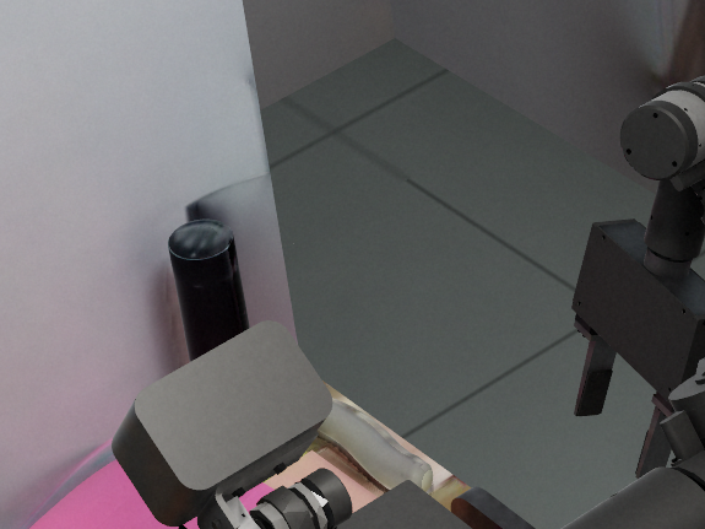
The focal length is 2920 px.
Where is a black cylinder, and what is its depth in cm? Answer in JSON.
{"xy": [207, 329], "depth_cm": 255.8}
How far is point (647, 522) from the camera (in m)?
1.886
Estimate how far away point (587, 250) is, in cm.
242.3
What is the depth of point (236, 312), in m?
2.560
